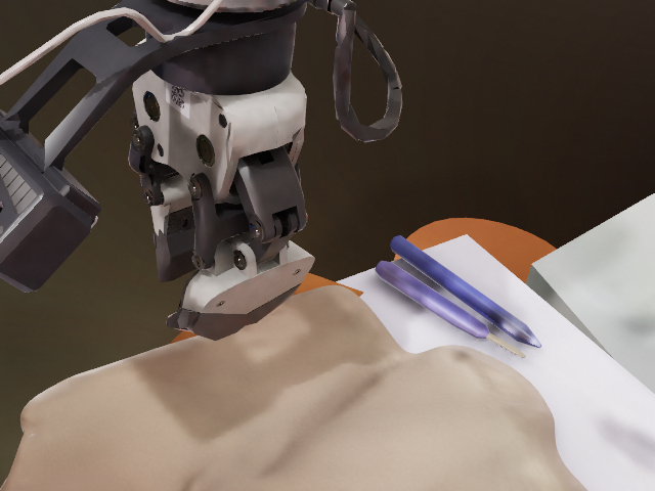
| the purple handled screwdriver at [452, 311] camera distance | 54 centimetres. |
| which farther the blue pen at [483, 305] or the spot at [223, 55] | The blue pen at [483, 305]. |
| excess range of the spot at [349, 359] relative to the spot at [35, 101] | 16 centimetres. |
| the spot at [333, 321] distance to camera | 53 centimetres. |
| depth at the spot at [185, 417] | 47 centimetres. |
| distance camera to the spot at [84, 437] | 46 centimetres. |
